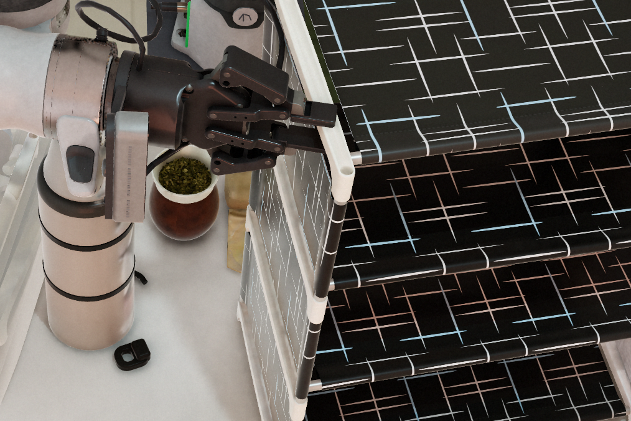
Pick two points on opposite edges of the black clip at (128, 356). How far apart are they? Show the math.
Physical span ≈ 4.3 cm
Opposite edges: (115, 362), (149, 349)
Span in the image = sqrt((149 - 115)^2 + (362 - 349)^2) = 36 px
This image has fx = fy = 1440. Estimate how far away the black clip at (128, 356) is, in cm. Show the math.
Distance from the camera = focal length * physical span / span in the image = 1440 * 4.3 / 36 = 172.0 cm
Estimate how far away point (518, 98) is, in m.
1.273
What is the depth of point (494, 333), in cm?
156.1
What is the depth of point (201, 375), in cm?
171.6
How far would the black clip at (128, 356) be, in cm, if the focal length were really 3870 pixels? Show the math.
Distance from the camera = focal length * physical span / span in the image = 3870 * 4.3 / 36 = 462.2 cm
